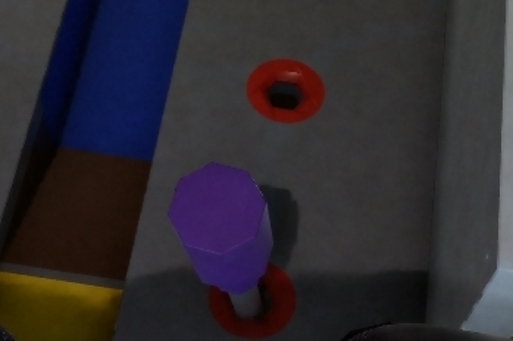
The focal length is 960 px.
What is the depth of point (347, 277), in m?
0.21
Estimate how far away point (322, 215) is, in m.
0.22
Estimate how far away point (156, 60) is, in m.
0.26
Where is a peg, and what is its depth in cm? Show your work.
Position in the image: (199, 213)
Edge pixels: (191, 263), (270, 224)
Apparent span = √((270 − 191)² + (263 − 224)²) = 88 px
Real span ≈ 1.4 cm
Depth = focal length × real span ÷ apparent span = 960 × 1.4 ÷ 88 = 15.3 cm
